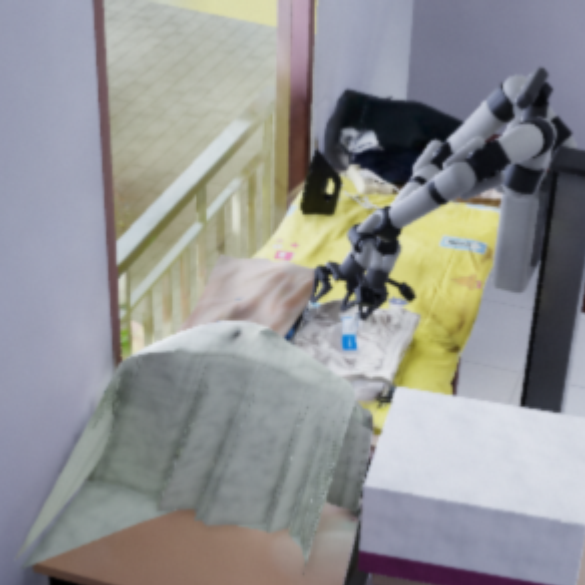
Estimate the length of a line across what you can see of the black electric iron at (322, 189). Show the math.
Actual size ≈ 16.7 cm
Opposite edges: (317, 214), (328, 160)
Size in the image = √((328 − 317)² + (214 − 160)²) = 55 px
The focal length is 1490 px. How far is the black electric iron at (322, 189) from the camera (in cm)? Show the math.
Distance from the camera = focal length × actual size ÷ size in the image = 1490 × 16.7 ÷ 55 = 452.4 cm
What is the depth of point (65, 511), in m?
3.30
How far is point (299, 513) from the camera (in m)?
3.30
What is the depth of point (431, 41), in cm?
537.5
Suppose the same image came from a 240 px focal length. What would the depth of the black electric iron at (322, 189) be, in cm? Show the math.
Distance from the camera = focal length × actual size ÷ size in the image = 240 × 16.7 ÷ 55 = 72.9 cm
